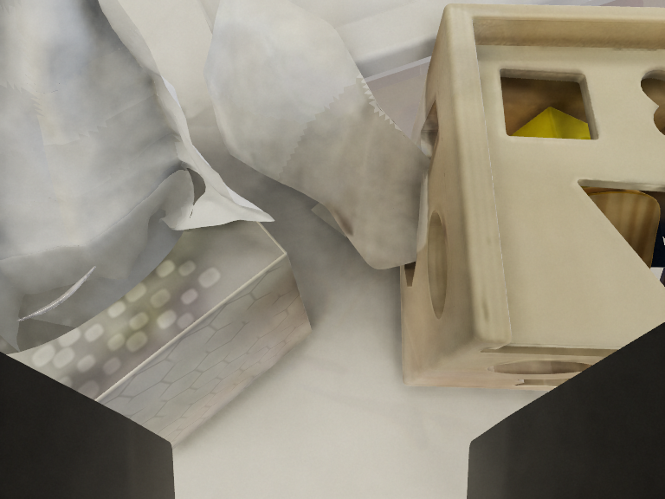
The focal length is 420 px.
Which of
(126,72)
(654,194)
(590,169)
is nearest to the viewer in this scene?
(126,72)

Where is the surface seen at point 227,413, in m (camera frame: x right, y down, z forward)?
(-0.061, 0.096, 0.245)

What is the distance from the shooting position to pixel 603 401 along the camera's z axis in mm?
36

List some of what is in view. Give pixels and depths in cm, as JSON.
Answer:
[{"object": "loose tissue", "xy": [294, 80], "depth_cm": 17.6}]

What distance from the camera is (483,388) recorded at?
0.816ft

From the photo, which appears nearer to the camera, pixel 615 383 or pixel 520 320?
pixel 615 383

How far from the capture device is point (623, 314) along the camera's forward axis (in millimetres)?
134

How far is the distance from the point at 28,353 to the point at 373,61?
17.0 centimetres

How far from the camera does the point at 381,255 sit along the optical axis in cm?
23.4

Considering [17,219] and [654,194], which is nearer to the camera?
[17,219]

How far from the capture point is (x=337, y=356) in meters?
0.26

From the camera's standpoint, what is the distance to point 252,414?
244mm

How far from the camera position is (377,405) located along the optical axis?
0.806 feet

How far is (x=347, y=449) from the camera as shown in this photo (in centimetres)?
23.7

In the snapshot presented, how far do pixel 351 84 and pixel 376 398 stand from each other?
17.2 cm

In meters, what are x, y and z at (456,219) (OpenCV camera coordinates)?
(0.042, -0.010, 0.142)

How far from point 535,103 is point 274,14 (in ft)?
0.44

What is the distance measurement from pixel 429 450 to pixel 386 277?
10.4cm
